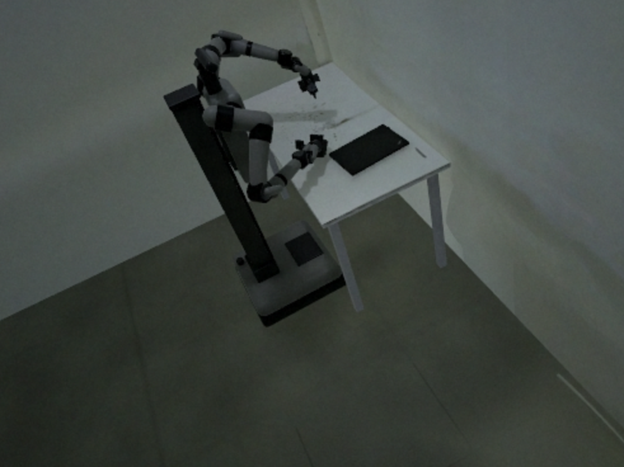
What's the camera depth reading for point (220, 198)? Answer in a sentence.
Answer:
That's 2.3 m.
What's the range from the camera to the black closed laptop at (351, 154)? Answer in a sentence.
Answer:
The black closed laptop at (351, 154) sits about 2.3 m away.
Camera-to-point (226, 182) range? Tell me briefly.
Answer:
2.2 m or so.
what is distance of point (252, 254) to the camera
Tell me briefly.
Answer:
Around 2.5 m.
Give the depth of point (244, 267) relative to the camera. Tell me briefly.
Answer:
About 2.7 m.
